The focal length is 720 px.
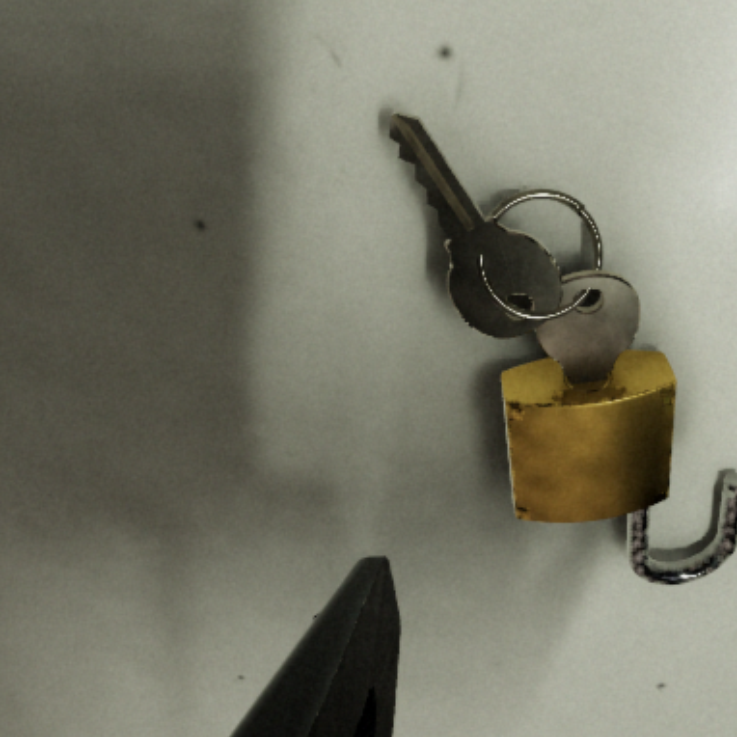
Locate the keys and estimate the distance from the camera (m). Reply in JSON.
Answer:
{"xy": [477, 267], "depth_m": 0.089}

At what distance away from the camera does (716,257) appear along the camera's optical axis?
9.0cm

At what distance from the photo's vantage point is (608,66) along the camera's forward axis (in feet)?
0.252

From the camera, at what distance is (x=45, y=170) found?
0.102m

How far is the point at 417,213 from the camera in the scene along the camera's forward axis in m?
0.095

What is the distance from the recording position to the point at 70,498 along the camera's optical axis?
145mm

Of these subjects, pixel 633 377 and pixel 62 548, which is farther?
pixel 62 548

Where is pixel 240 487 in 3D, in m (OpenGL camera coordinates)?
(-0.020, -0.019, -0.136)

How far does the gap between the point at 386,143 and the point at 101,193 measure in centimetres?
3.9

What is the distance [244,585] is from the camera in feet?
0.508

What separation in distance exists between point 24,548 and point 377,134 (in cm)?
11.1

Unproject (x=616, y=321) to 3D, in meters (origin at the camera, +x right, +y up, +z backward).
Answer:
(0.033, 0.006, -0.092)

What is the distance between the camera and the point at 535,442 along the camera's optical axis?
101 millimetres

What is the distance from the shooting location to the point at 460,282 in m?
0.091

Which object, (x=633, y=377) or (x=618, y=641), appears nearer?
(x=633, y=377)

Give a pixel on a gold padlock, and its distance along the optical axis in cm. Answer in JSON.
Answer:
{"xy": [556, 425], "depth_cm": 9.8}

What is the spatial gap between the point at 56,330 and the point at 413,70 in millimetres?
69
